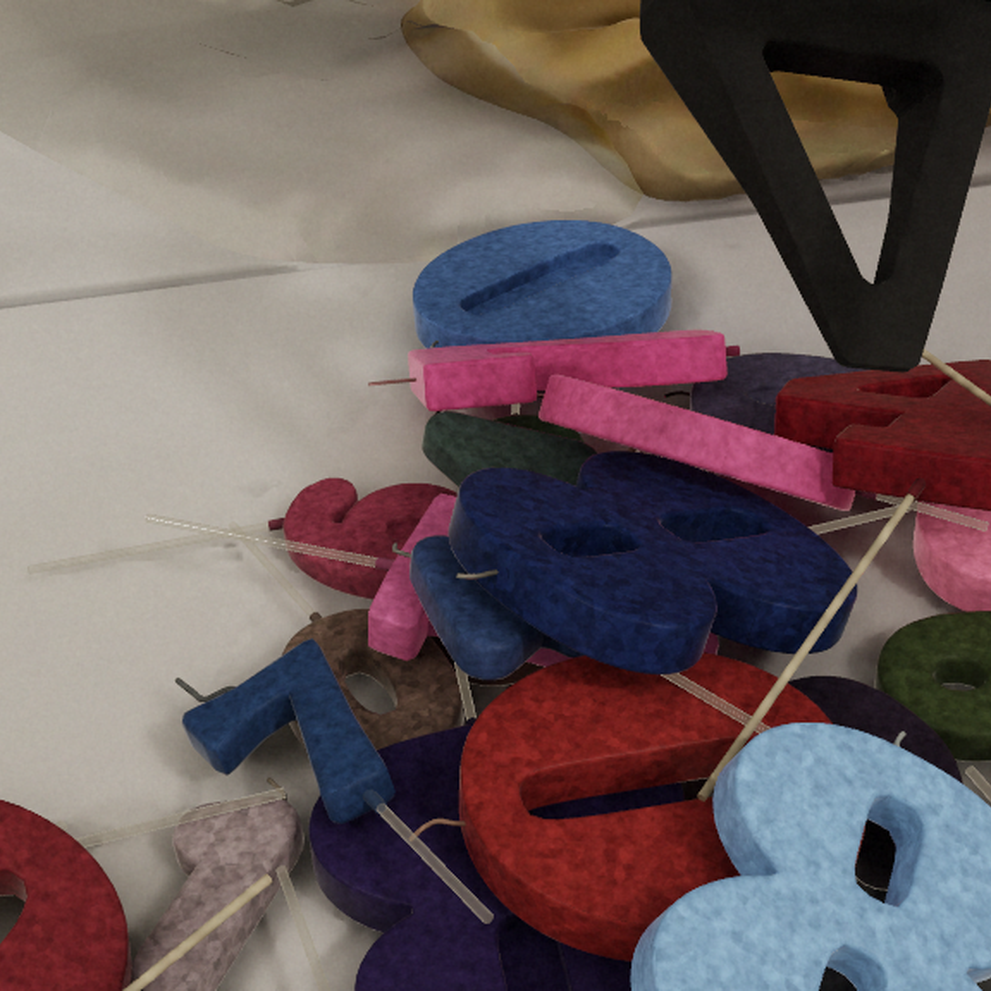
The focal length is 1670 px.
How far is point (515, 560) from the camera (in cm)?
31.1
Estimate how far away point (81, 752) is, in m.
0.347
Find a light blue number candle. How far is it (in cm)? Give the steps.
Pixel: (819, 797)
Endpoints: (840, 726), (840, 973)
Size in pixels = 973 - 726 = 247 px
Actual size ≈ 4.1 cm
Depth = focal length * actual size / size in pixels = 1670 * 4.1 / 247 = 27.7 cm
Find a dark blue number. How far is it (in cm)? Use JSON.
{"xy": [673, 527], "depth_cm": 34.8}
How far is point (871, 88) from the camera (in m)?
0.503
